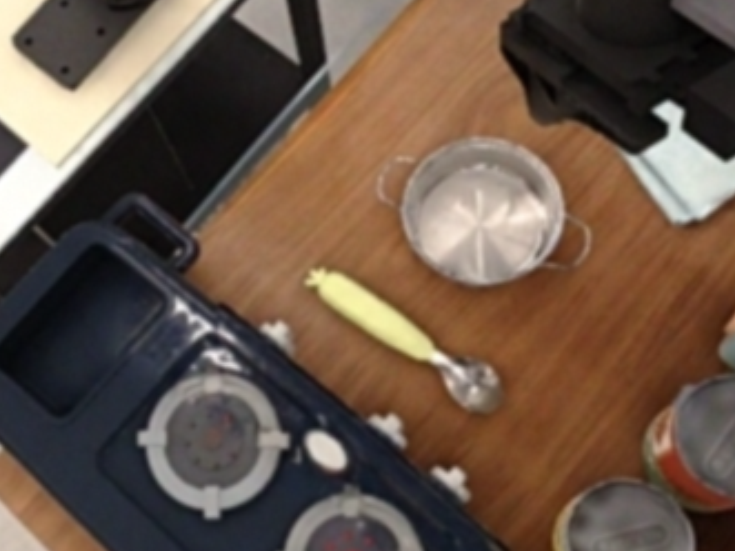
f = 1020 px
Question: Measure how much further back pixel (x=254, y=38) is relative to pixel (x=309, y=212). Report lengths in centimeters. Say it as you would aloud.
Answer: sixty-three centimetres

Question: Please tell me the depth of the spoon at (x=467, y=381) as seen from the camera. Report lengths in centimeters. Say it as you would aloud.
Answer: sixty-five centimetres

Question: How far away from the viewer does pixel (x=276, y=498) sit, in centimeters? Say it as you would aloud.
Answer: sixty-one centimetres

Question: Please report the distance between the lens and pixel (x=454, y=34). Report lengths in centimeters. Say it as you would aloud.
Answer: seventy-four centimetres

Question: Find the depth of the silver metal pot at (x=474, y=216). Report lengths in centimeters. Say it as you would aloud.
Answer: seventy centimetres

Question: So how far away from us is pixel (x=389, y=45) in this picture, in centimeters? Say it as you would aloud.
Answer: seventy-four centimetres

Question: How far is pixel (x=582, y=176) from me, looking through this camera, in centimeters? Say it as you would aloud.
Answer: seventy-one centimetres

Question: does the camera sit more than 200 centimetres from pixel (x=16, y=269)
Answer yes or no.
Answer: no

